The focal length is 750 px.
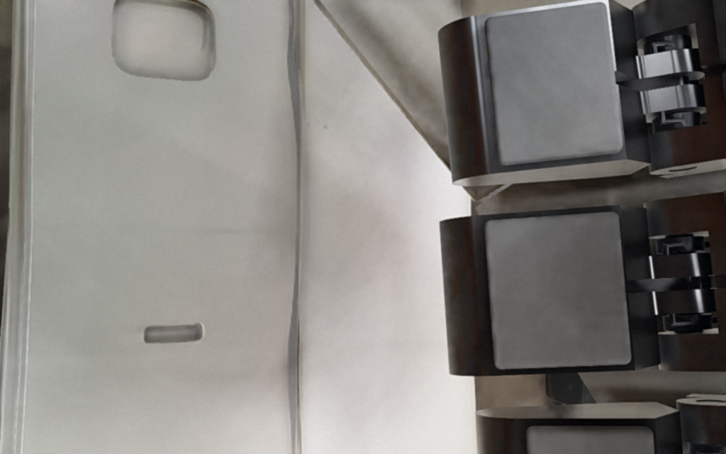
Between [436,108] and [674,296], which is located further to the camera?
[436,108]

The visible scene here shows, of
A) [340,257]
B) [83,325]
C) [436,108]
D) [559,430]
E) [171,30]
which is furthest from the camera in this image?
[340,257]

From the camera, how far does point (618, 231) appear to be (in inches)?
5.09

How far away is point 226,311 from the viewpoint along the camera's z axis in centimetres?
32.0

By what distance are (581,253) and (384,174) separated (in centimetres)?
23.9

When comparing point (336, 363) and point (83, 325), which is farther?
point (336, 363)

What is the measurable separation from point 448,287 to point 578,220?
0.086 feet

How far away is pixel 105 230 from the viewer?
11.86 inches

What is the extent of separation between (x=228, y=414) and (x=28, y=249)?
0.105 meters

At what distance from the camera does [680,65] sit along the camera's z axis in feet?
0.441

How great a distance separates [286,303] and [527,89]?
22.0cm

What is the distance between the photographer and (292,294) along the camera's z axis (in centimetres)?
33.4

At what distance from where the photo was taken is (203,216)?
318mm

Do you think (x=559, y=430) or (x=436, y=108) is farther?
(x=436, y=108)

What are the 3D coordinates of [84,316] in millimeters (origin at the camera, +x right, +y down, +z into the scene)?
(-109, 35, 295)

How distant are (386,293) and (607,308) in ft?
0.777

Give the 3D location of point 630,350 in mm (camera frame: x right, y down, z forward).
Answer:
(45, 21, 128)

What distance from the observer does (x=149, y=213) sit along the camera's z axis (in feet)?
1.013

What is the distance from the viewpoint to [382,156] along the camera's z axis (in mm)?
365

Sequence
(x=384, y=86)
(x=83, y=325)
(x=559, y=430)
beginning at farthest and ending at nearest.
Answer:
(x=83, y=325) → (x=384, y=86) → (x=559, y=430)

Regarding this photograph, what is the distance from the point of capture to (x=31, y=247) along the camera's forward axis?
0.291 meters

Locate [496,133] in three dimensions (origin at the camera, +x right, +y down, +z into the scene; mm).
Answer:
(23, -16, 130)

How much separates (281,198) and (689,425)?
22.9 cm
